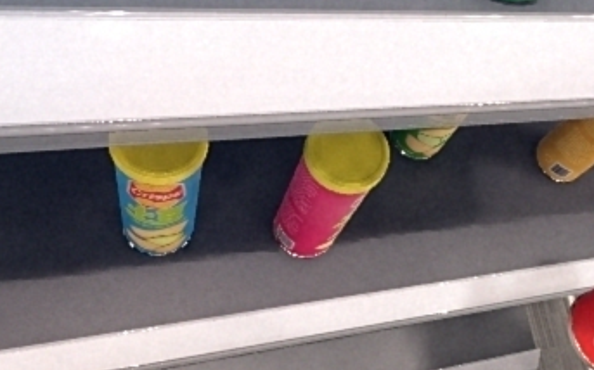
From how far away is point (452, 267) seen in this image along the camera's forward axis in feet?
2.607

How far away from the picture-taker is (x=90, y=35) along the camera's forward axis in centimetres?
25.8

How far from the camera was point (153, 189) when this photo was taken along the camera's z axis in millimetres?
579

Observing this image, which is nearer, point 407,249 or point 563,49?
point 563,49

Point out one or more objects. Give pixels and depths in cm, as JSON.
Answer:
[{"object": "blue chip can", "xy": [151, 225], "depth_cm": 66.0}, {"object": "pink chip can", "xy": [319, 208], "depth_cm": 63.3}]

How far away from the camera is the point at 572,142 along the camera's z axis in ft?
2.582

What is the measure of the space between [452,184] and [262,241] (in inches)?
9.45

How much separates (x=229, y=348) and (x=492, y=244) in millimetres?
321

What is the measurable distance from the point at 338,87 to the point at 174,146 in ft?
0.988

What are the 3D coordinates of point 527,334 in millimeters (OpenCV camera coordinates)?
(403, 264, 1184)

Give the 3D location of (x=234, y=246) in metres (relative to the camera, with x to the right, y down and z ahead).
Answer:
(-0.061, 0.064, 0.764)

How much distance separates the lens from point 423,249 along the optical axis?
0.797m

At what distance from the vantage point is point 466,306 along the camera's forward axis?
79.2cm

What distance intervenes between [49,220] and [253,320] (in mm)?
221

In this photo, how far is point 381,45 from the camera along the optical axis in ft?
0.923

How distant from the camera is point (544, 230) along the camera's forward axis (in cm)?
83.2
